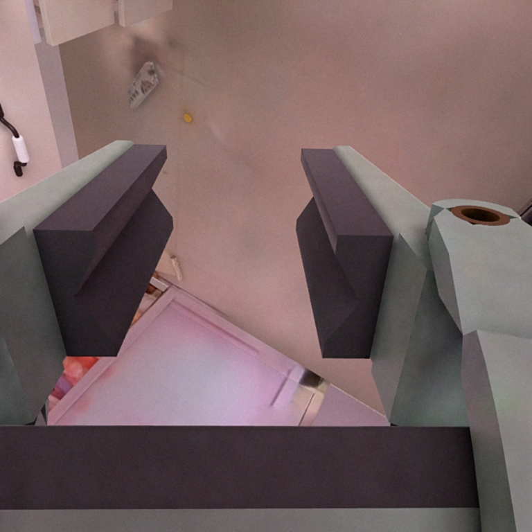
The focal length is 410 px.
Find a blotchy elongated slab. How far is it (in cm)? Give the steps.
Pixel: (136, 98)
Opposite edges: (134, 80), (151, 90)
Span in the image = √((151 − 134)² + (90 − 80)²) = 20 px
Actual span ≈ 5.4 cm
Distance = focal length × actual span ÷ span in the image = 410 × 5.4 ÷ 20 = 110.7 cm
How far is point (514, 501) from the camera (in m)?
0.02
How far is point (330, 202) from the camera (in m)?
0.06
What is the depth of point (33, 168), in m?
0.58
